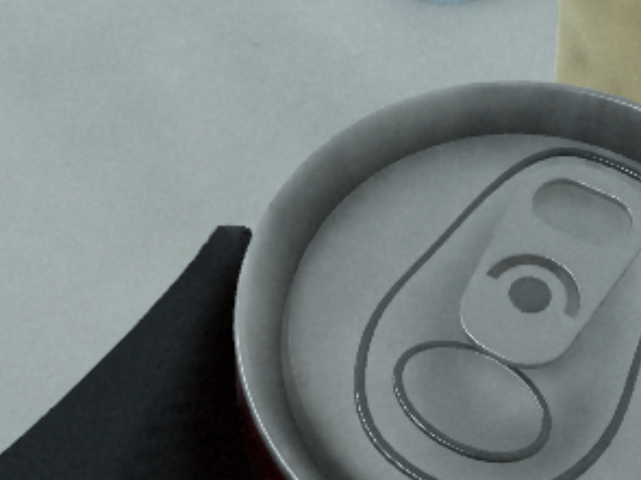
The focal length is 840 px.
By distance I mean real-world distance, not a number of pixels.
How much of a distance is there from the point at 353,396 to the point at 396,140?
30mm

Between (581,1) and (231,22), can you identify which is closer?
(581,1)

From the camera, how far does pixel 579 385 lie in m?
0.07

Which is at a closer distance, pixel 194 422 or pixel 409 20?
pixel 194 422

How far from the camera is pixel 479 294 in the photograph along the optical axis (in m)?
0.08

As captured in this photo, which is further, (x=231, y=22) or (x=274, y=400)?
(x=231, y=22)

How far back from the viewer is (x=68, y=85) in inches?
13.56

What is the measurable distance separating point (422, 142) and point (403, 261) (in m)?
0.02

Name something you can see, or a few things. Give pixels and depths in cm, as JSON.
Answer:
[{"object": "red drink can", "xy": [637, 352], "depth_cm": 7.2}]

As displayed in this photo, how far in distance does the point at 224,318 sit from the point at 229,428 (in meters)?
0.01

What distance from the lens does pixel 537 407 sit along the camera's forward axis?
0.232ft

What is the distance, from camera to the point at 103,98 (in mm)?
338

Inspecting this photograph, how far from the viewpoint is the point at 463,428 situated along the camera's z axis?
0.07m

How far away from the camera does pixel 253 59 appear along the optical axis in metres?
0.34

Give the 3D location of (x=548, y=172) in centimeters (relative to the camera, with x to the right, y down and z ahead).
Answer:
(2.4, -0.7, 8.4)

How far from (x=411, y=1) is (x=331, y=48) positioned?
4.4cm

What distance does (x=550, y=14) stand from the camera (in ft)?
1.11

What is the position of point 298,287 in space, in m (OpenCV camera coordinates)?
(-0.002, 0.005, 0.082)
